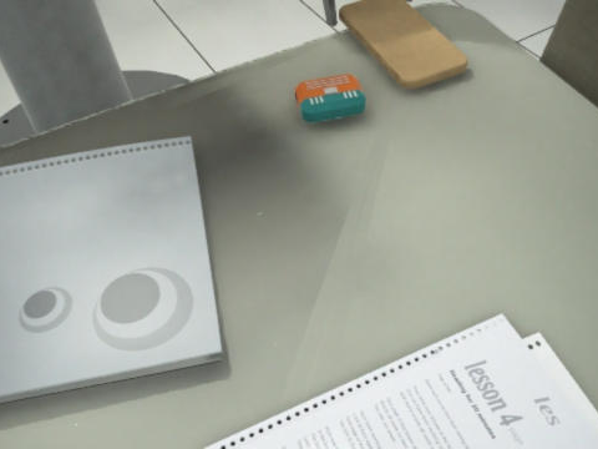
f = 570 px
Let me know how far beyond the grey-white booklet at x=136, y=303 the phone at x=411, y=36 sits along the viewing direction. (Unit: mm)
Answer:
177 mm
Hey, which is nearer the camera, the point at x=137, y=14 or the point at x=358, y=398?
Answer:
The point at x=358, y=398
Camera-to-point at x=118, y=326 range (mm)?
Answer:
391 mm
Looking at this photo, what's the depth of the point at x=488, y=428 (mm)?
Answer:
336 mm
What's the range from the camera to the point at x=400, y=376 (mm)?
Answer:
359 mm
